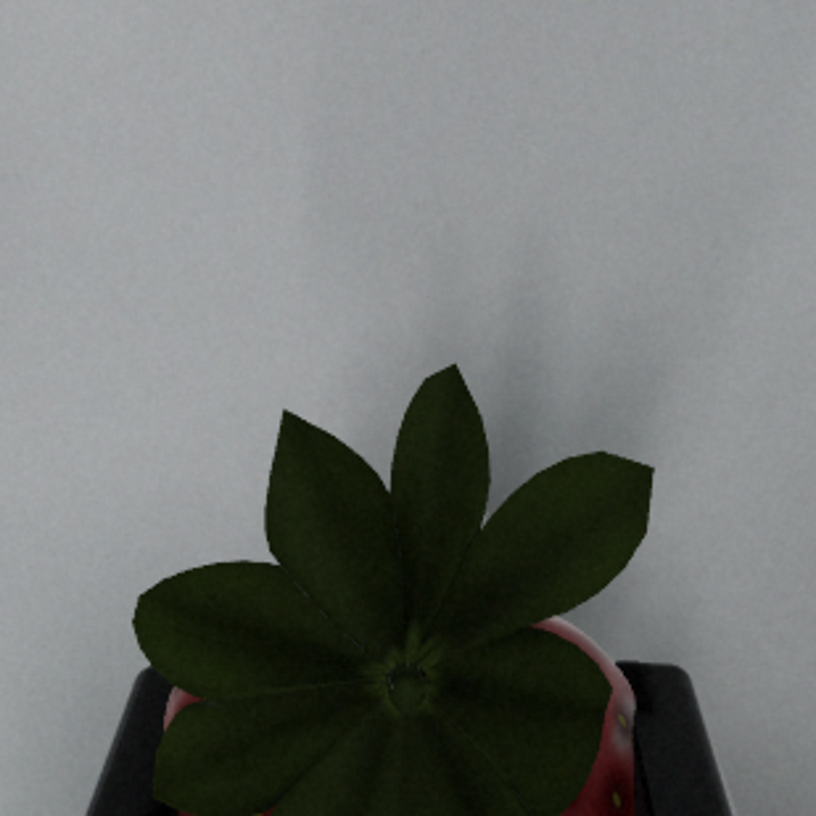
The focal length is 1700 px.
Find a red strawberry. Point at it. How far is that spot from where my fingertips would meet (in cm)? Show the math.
Where the fingertips would meet: at (411, 765), depth ≈ 15.4 cm
Red strawberry: at (349, 748), depth ≈ 12.2 cm
Forward = object depth - fingertip depth = 12.2 - 15.4 = -3.2 cm
Right of the fingertips ≈ -0.4 cm
Down from the fingertips ≈ -1.1 cm
Distance = sqrt(forward^2 + right^2 + down^2) = sqrt((-3.2)^2 + (-0.4)^2 + (-1.1)^2) = 3.4 cm
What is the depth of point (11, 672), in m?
0.20
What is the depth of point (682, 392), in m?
0.20
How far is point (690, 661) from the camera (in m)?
0.21
